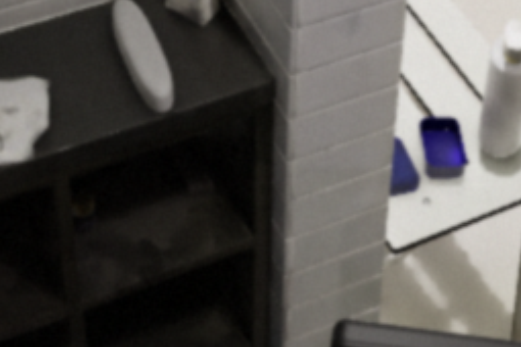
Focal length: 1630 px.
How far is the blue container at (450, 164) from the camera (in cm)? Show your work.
True size ≈ 6.5 cm
Edges: (421, 151), (463, 144)
Apparent size = √((463 - 421)² + (151 - 144)²) = 43 px
Distance = focal length × true size / apparent size = 1630 × 6.5 / 43 = 246.4 cm
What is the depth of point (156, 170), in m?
2.213
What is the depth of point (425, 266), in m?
2.923
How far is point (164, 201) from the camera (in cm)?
217.5
